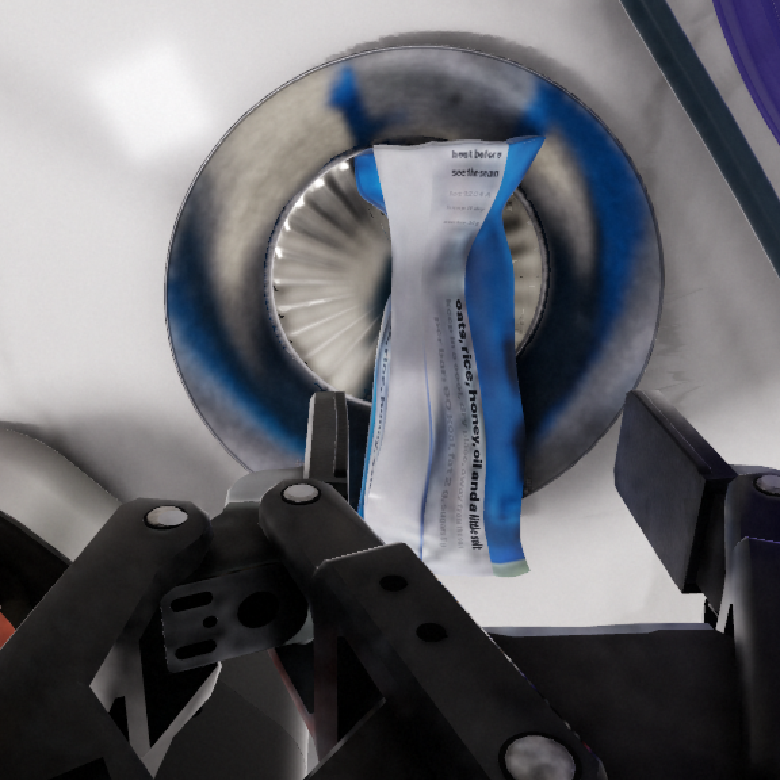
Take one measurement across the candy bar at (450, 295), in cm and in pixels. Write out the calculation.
Actual span ≈ 12.3 cm
Opposite edges: (450, 140), (450, 575)
Span in the image = 575 − 140 = 435 px
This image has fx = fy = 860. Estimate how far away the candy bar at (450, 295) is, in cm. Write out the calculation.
Depth = focal length × actual span ÷ span in the image = 860 × 12.3 ÷ 435 = 24.3 cm
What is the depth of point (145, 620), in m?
0.102
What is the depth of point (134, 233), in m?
0.248
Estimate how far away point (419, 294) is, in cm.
22.4
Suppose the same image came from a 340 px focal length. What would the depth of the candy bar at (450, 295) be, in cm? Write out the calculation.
Depth = focal length × actual span ÷ span in the image = 340 × 12.3 ÷ 435 = 9.6 cm
